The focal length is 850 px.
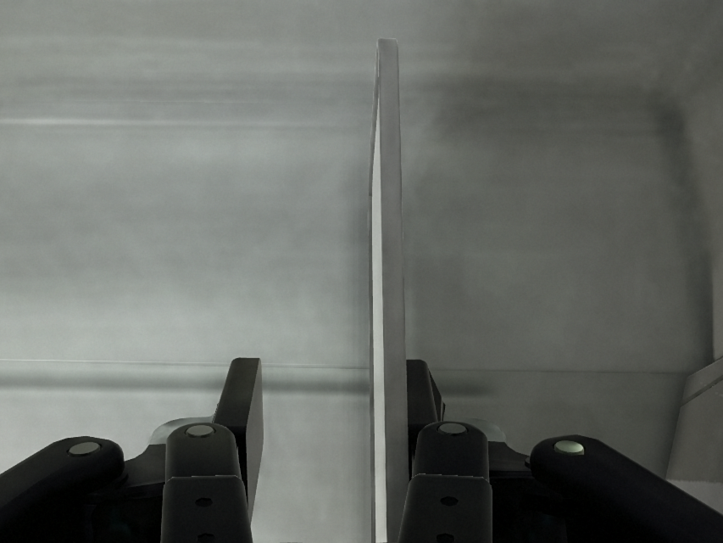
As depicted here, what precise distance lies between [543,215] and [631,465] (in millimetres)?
138

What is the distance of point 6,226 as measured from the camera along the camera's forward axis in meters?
0.261

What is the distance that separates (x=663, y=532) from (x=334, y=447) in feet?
0.442

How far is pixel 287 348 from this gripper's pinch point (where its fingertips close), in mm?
60

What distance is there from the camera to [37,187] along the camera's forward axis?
0.265 m

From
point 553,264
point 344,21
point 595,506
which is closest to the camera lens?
point 595,506

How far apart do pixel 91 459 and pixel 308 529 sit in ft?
0.374

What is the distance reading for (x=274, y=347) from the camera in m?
0.252

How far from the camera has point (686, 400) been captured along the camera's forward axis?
247 millimetres

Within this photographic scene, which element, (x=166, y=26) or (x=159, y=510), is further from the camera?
(x=166, y=26)

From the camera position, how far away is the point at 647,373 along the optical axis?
254 mm

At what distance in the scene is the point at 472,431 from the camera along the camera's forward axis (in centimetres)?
14.9

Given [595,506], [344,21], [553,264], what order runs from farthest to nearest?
1. [553,264]
2. [344,21]
3. [595,506]

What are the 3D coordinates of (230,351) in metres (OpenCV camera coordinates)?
(-0.039, 0.024, 0.251)

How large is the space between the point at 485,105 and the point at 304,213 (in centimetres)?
6.7

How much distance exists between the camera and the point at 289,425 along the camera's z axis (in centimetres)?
24.6

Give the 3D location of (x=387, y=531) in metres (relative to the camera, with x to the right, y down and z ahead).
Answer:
(0.005, 0.046, 0.150)

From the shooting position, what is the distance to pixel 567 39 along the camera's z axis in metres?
0.246

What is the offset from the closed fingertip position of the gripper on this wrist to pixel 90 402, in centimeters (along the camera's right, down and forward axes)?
(-7.2, 0.8, 5.2)

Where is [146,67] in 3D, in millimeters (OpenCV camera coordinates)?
(-66, -62, 259)

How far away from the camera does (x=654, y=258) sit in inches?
10.37

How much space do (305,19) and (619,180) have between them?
0.362ft

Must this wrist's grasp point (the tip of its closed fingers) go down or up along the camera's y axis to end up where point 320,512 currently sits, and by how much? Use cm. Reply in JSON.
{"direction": "down", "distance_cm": 3.8}

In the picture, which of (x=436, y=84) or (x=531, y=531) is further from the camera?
(x=436, y=84)

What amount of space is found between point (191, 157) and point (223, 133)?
0.51 inches

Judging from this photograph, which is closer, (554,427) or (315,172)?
(554,427)

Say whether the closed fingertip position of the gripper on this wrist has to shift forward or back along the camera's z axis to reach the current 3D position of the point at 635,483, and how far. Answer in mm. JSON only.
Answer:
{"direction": "back", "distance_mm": 62}
